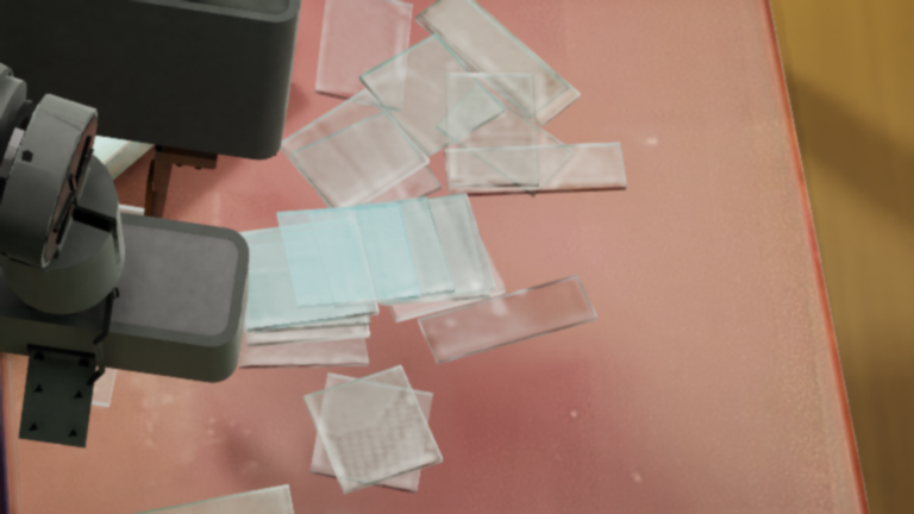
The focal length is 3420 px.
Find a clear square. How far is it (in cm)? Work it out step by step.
Position in the image: (356, 420)
Opposite edges: (356, 379), (389, 479)
Size in the image = sqrt((389 - 356)^2 + (479 - 379)^2) = 105 px
Physical size ≈ 5.1 cm
Distance = focal length * physical size / size in the image = 3420 * 5.1 / 105 = 166.1 cm
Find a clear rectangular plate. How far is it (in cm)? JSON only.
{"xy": [325, 353], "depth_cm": 157.0}
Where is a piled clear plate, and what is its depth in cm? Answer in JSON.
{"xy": [407, 92], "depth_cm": 162.9}
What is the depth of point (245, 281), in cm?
131.0
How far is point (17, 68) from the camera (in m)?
1.409
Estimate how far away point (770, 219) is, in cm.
162.8
